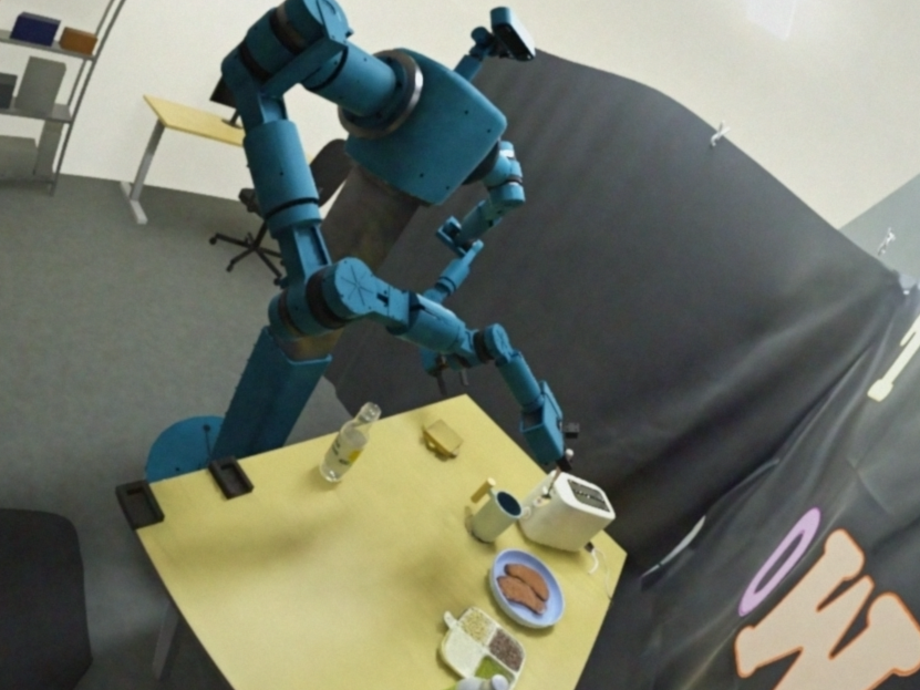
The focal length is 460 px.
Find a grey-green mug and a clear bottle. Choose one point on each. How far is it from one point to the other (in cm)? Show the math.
Grey-green mug: at (497, 514), depth ≈ 99.2 cm
Clear bottle: at (333, 471), depth ≈ 88.7 cm
Gap in the image plane ≈ 36.5 cm
Depth gap = 99.2 - 88.7 = 10.5 cm
Distance = √(gap in the image plane² + depth gap²) = √(36.5² + 10.5²) = 38.0 cm
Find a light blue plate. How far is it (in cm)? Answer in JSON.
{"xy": [557, 611], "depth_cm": 93.0}
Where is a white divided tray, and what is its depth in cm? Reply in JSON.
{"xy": [462, 647], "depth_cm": 71.9}
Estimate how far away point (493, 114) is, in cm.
80.3
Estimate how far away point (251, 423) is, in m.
1.074
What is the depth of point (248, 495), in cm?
74.9
